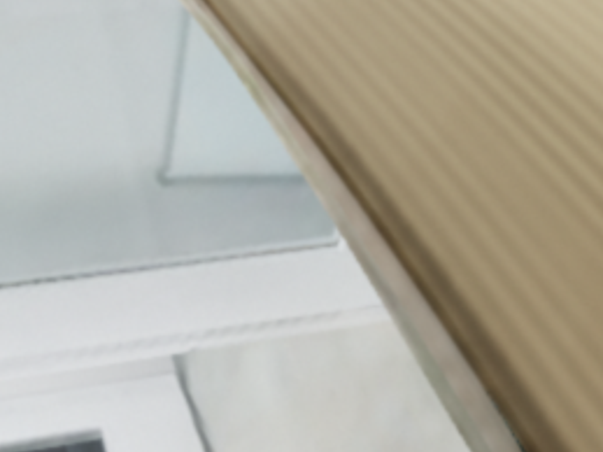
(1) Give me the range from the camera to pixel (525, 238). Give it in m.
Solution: 0.142 m
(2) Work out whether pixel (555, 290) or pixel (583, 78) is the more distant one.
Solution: pixel (583, 78)
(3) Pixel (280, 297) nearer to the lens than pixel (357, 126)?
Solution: no
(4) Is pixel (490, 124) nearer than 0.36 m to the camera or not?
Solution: yes
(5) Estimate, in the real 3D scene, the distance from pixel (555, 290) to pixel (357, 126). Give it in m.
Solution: 0.041 m
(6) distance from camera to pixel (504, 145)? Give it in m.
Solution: 0.155 m
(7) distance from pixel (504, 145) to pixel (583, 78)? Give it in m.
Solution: 0.018 m
